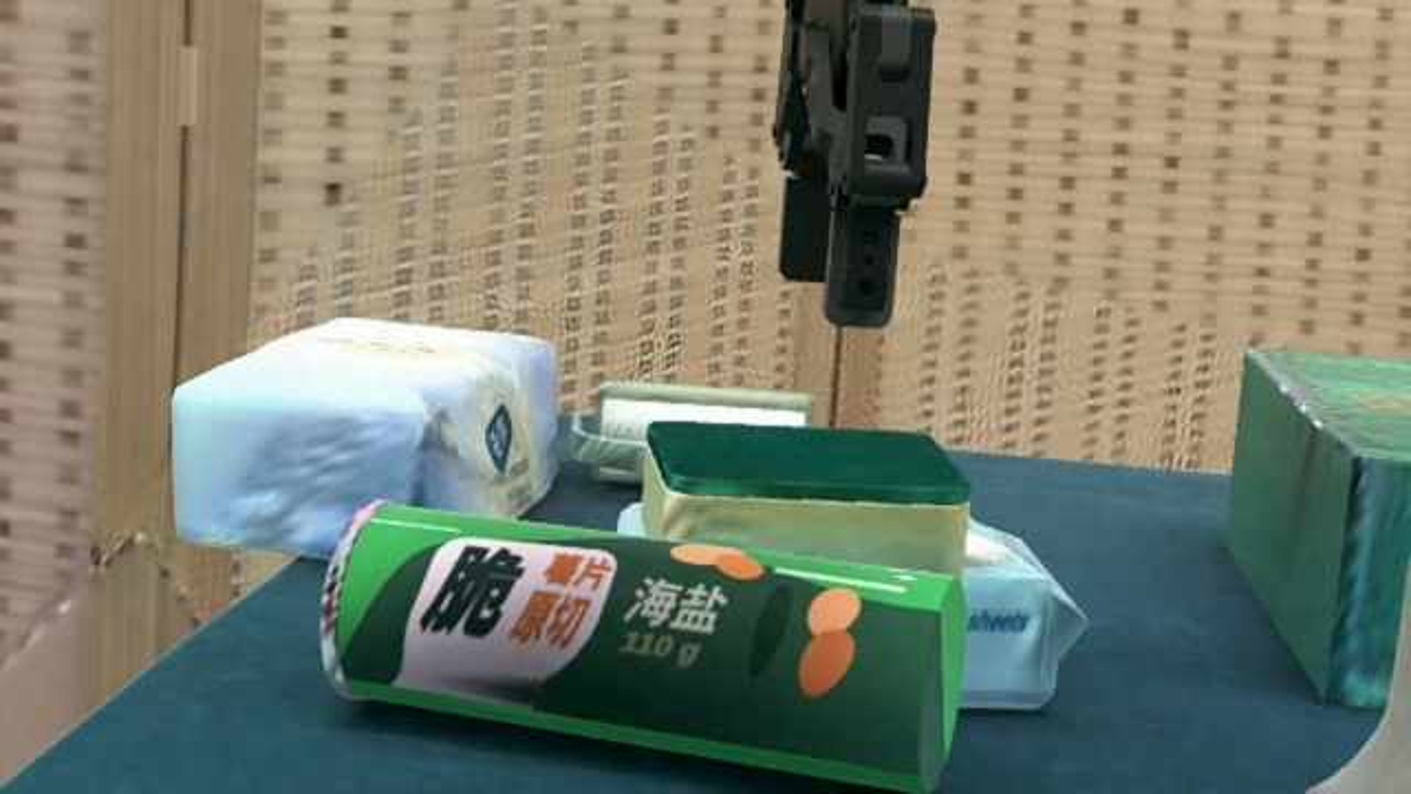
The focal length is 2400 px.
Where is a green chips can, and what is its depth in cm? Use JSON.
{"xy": [598, 667], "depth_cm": 75.3}
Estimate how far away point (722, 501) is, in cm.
80.7
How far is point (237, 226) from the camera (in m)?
1.36
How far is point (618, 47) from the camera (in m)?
1.55
